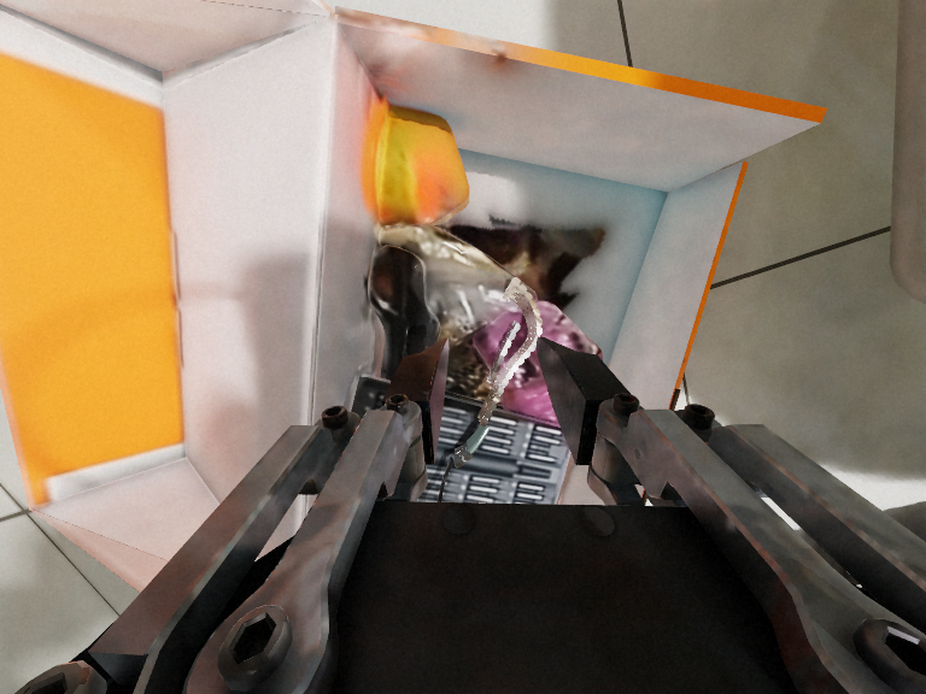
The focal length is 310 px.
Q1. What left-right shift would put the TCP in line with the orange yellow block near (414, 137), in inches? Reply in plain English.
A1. Compared with the fingertips, the orange yellow block near (414, 137) sits off to the side by 1.5 in left.

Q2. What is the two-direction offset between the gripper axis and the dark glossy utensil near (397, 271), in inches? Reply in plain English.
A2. Depth aside, aligning with the dark glossy utensil near (397, 271) needs a move of 2.0 in left and 0.9 in up.

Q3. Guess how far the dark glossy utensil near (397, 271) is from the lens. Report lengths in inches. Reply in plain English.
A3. In this image, the depth of the dark glossy utensil near (397, 271) is roughly 6.8 in.

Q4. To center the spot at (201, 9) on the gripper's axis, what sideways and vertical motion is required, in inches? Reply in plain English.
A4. To center the spot at (201, 9) on the tool axis, the gripper moves 4.2 in left and 4.7 in up.

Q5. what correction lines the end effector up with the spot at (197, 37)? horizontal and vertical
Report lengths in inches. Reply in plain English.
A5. In the wrist camera view, aligning the jaws with the spot at (197, 37) takes a move of 5.1 in left and 4.8 in up.

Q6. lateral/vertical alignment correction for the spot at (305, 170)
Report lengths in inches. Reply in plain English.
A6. Before approaching the spot at (305, 170), the arm must first move 2.8 in left and 2.6 in up.

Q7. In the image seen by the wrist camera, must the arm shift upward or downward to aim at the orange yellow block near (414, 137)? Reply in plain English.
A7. From the wrist cam's viewpoint, getting the tool on the orange yellow block near (414, 137) means going up.

